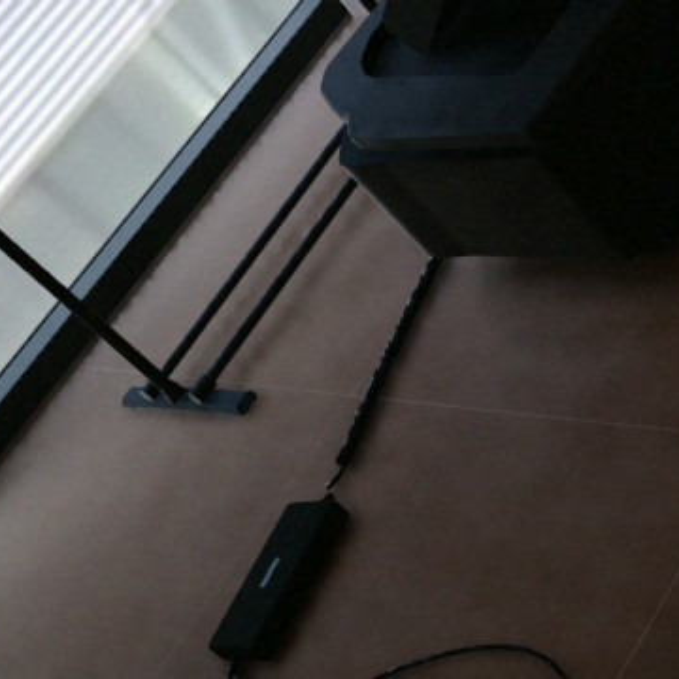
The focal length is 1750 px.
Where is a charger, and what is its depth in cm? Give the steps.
Location: (281, 555)
Opposite edges: (228, 672), (329, 492)
Span in pixels = sqrt((329 - 228)**2 + (672 - 492)**2) = 206 px
Real span ~ 25.3 cm
Depth = focal length * real span / span in pixels = 1750 * 25.3 / 206 = 214.9 cm
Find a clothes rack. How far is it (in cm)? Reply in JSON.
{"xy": [157, 398], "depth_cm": 267.0}
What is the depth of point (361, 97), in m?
2.227
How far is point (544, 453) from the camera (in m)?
1.963
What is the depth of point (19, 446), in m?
2.941
